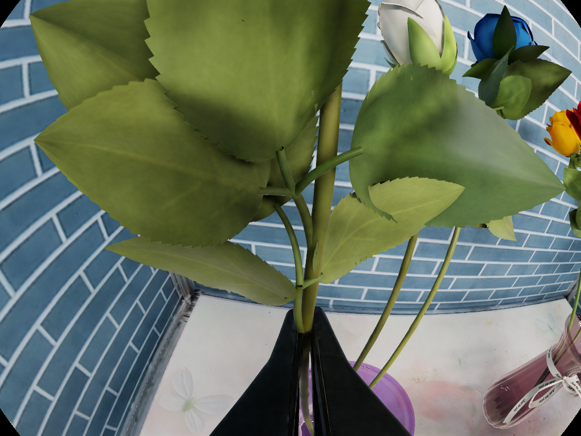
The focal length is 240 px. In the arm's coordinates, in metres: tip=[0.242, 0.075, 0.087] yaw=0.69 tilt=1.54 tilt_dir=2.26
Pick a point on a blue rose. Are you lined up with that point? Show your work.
Blue rose: pixel (517, 72)
Spot straight below the gripper: (294, 380)
Error right in the picture ~ 0.131 m
Error up in the picture ~ 0.061 m
Picture right, in the arm's axes = (cos(yaw), sin(yaw)) = (cos(0.69), sin(0.69)) = (0.771, 0.637)
Picture up, in the arm's axes = (-sin(yaw), cos(yaw)) = (-0.637, 0.771)
Move = error right * picture right + error up * picture up = 0.131 * (0.771, 0.637) + 0.061 * (-0.637, 0.771) = (0.062, 0.130) m
New position = tip + move = (0.242, 0.075) + (0.062, 0.130) = (0.304, 0.205) m
Length of the move = sqrt(0.062**2 + 0.130**2) = 0.144 m
Lined up (within 0.02 m)? 0.144 >= 0.02, so no
